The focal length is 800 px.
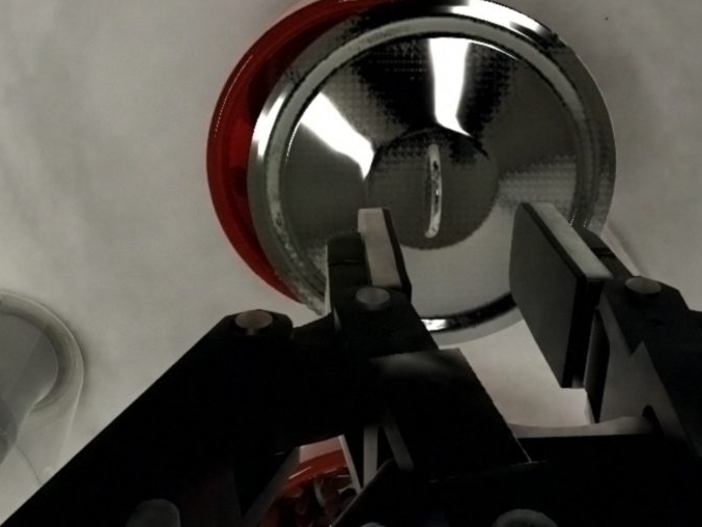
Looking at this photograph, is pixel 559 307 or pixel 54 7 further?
pixel 54 7

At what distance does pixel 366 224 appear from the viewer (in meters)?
0.15

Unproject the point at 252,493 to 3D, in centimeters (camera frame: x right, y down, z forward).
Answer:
(-1.4, 3.3, 11.5)

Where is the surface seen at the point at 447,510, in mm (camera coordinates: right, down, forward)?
(9, 23, 74)

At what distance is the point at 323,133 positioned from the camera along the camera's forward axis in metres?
0.21

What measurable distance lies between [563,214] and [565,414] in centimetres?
15.1

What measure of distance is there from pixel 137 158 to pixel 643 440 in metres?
0.23

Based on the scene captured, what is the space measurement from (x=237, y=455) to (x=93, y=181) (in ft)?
0.65

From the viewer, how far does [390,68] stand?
0.660 feet

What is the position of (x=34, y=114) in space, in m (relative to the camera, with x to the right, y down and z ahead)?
(-0.112, -0.053, 0.280)

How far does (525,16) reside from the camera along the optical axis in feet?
0.64

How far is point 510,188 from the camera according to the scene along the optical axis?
21.2cm

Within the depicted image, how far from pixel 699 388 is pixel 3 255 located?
272 millimetres

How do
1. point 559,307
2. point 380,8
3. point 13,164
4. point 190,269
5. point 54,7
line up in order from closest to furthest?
point 559,307 → point 380,8 → point 54,7 → point 13,164 → point 190,269

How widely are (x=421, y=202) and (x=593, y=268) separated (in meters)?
0.08

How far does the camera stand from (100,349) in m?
0.32

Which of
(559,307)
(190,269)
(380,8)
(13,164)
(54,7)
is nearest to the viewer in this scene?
(559,307)

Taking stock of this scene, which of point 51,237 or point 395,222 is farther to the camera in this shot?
point 51,237

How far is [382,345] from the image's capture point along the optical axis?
11.2 centimetres

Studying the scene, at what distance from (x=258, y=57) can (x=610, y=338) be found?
0.12m

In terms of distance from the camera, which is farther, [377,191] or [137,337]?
[137,337]

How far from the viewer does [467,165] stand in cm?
20.8

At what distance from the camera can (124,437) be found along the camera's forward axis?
94 millimetres
